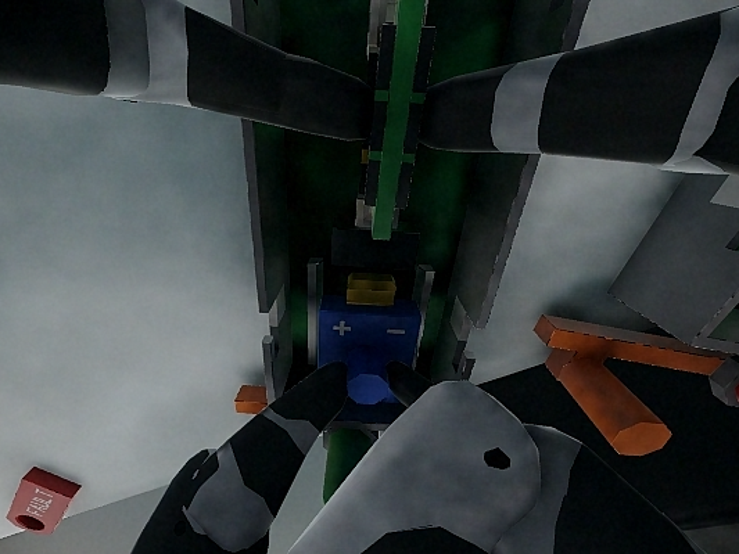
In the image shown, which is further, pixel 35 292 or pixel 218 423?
pixel 218 423

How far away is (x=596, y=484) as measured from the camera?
0.086 feet

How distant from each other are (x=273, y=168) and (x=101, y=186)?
7.3cm

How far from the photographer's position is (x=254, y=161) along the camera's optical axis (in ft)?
0.223

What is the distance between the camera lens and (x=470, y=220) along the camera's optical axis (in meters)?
0.100

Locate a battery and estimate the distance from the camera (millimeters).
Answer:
(375, 319), 97 millimeters

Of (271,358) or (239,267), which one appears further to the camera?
(239,267)

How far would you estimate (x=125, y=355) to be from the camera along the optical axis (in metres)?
0.134

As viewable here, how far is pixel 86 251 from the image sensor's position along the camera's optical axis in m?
0.110

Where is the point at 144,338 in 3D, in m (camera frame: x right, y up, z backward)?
(-0.107, -0.029, -0.129)

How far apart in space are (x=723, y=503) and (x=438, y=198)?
0.275 metres

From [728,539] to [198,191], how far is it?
0.365 metres

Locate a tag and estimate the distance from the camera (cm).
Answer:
(51, 497), 17.4 cm

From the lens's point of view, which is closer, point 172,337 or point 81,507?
point 172,337

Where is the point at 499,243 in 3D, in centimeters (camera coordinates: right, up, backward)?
(3.3, 0.9, -8.0)

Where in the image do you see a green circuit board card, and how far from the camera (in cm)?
(383,186), 6.0 cm

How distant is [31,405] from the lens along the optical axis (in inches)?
5.83

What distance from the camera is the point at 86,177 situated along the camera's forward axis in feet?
0.320

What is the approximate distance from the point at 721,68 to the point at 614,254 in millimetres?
106

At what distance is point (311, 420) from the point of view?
0.082 meters
